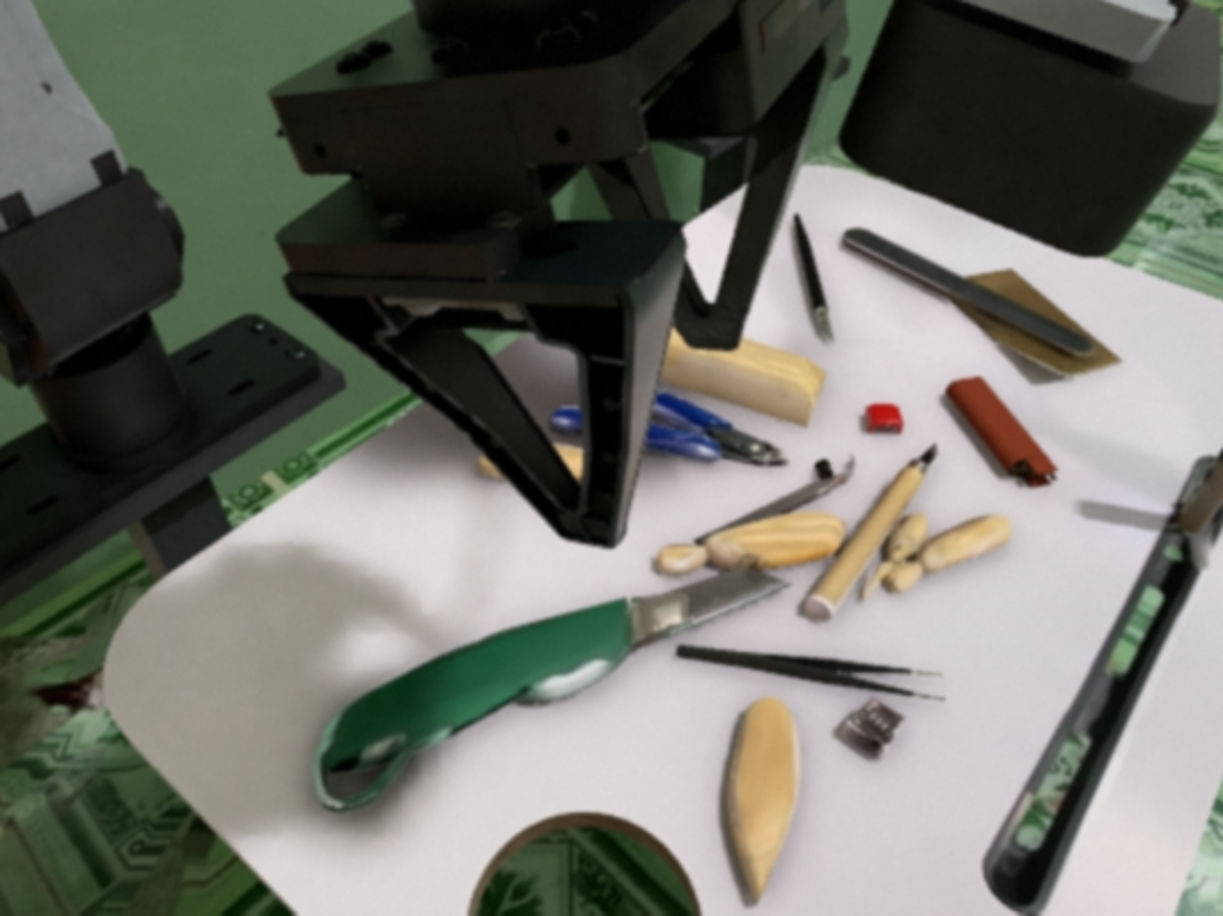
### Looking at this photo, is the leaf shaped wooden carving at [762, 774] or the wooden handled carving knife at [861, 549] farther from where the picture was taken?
wooden handled carving knife

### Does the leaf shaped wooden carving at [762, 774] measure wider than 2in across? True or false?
False

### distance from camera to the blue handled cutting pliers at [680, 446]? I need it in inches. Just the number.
18.1

